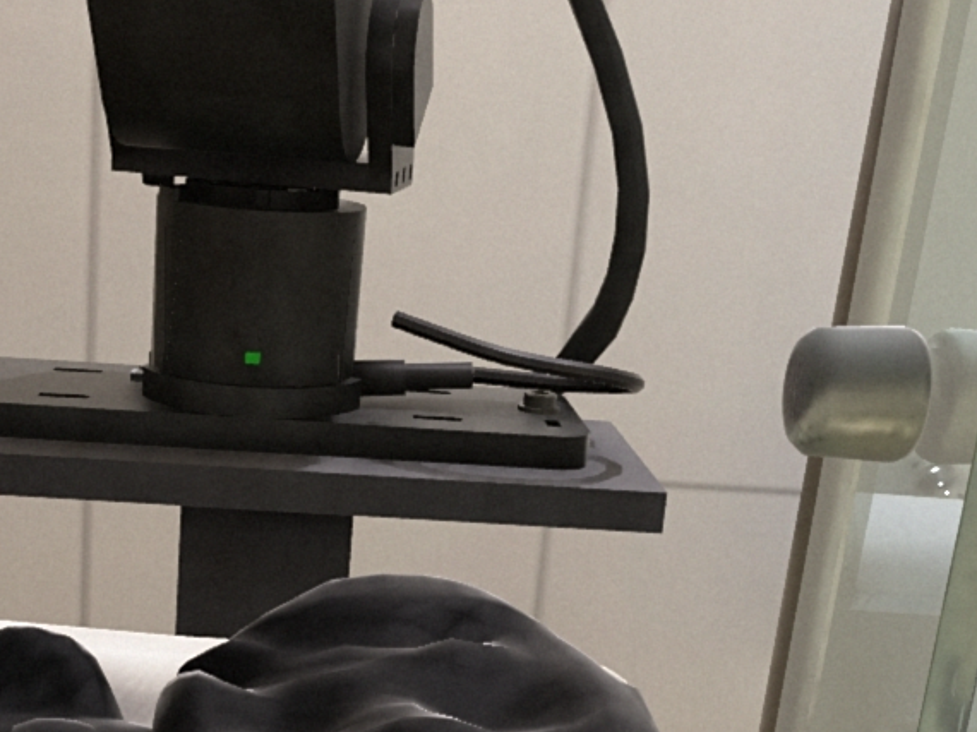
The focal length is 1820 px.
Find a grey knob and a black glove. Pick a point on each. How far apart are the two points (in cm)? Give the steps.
Grey knob: at (840, 393), depth ≈ 32.7 cm
Black glove: at (391, 671), depth ≈ 29.7 cm
Gap across the image ≈ 9.5 cm
Depth gap = 32.7 − 29.7 = 3.0 cm
Total distance = √(gap across the image² + depth gap²) = √(9.5² + 3.0²) = 10.0 cm
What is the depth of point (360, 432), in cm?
52.2
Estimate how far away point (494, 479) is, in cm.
51.1
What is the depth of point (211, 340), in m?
0.52
